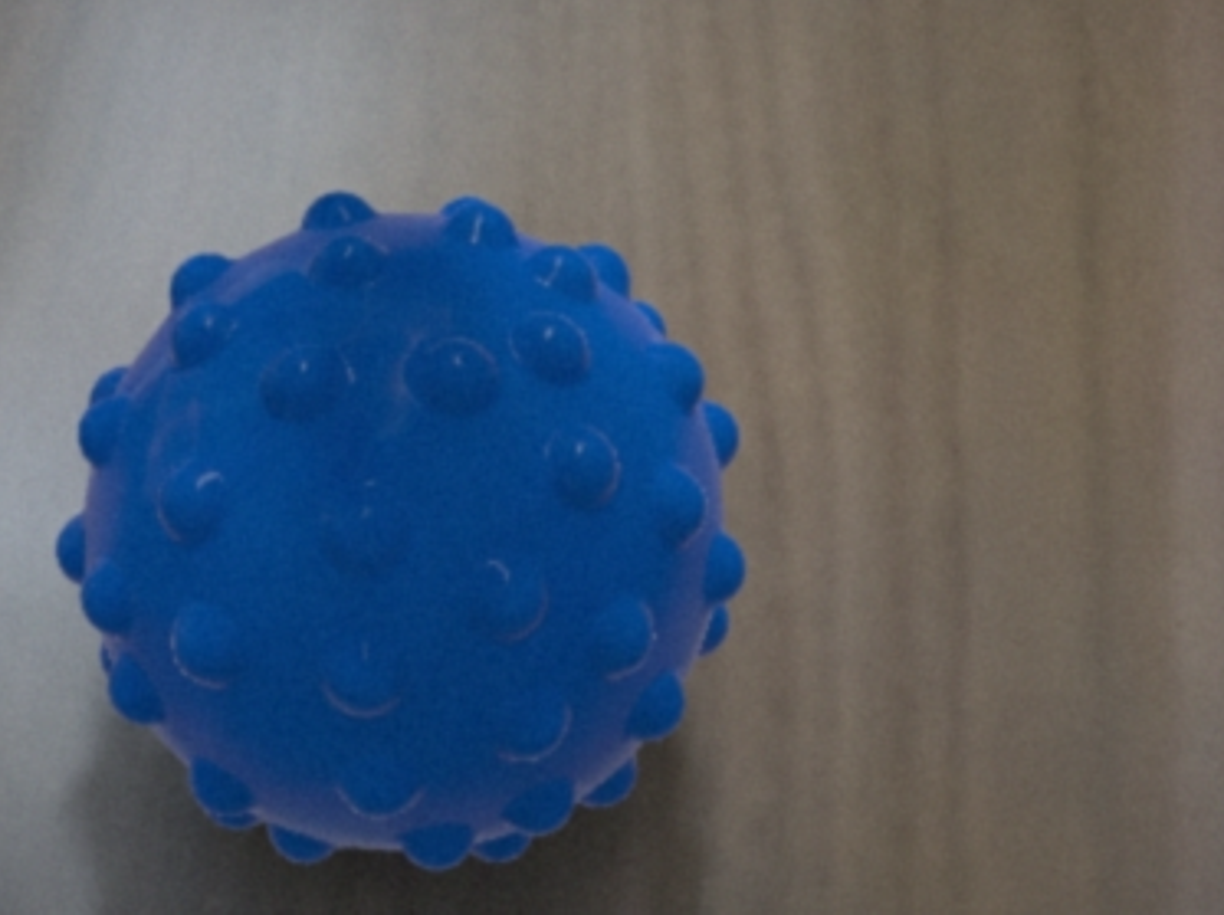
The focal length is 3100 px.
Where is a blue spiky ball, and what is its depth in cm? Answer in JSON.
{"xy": [375, 585], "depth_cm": 25.7}
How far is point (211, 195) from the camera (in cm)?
33.8
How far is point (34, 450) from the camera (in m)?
0.319
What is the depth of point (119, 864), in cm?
29.6
